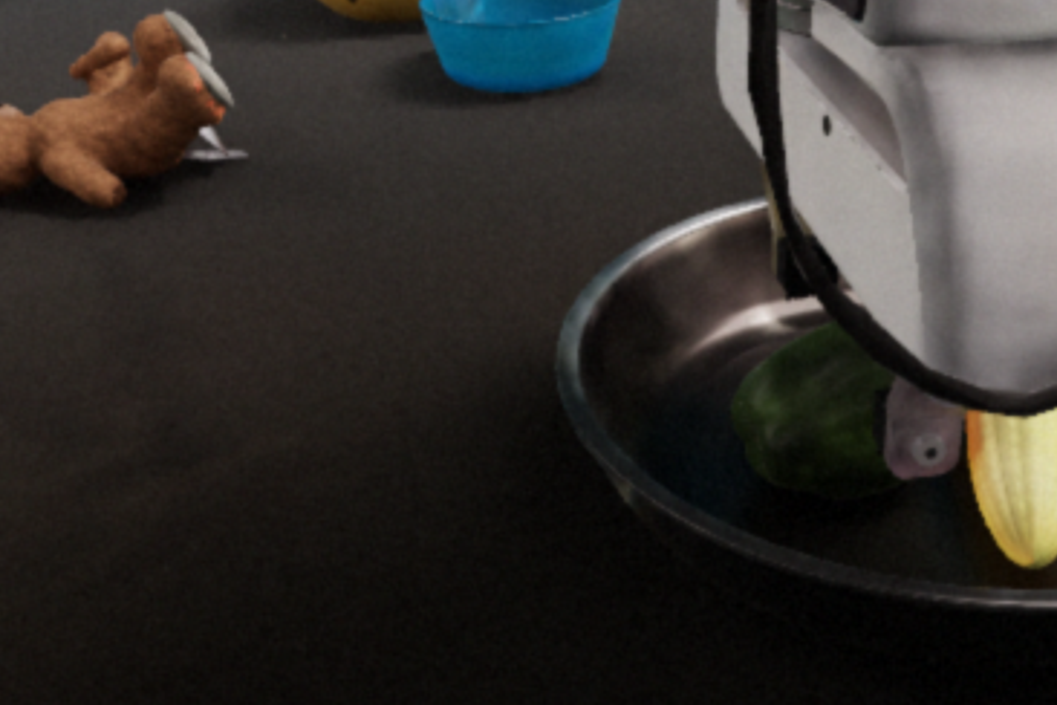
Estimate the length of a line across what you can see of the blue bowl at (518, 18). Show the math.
Real size ≈ 10.2 cm
Edges: (430, 31), (612, 31)
Apparent size = 612 - 430 = 182 px
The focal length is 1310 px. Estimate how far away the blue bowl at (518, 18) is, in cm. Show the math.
Depth = focal length × real size / apparent size = 1310 × 10.2 / 182 = 73.4 cm
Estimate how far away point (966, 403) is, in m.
0.223
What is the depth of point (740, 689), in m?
0.322
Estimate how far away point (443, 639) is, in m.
0.341
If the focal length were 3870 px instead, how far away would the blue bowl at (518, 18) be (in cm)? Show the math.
Depth = focal length × real size / apparent size = 3870 × 10.2 / 182 = 216.9 cm
